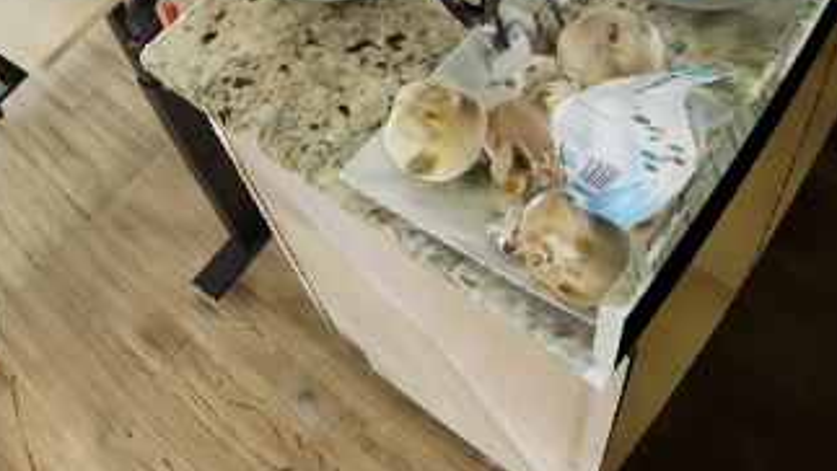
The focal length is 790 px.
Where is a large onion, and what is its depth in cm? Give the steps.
Pixel: (452, 133)
Opposite edges: (399, 164), (471, 92)
Size in the image = √((471 − 399)² + (164 − 92)²) = 102 px
Real size ≈ 8.8 cm
Distance from the camera = focal length × real size ÷ size in the image = 790 × 8.8 ÷ 102 = 68.2 cm
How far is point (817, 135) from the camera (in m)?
1.58
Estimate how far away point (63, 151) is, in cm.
214.2
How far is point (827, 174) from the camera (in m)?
1.65
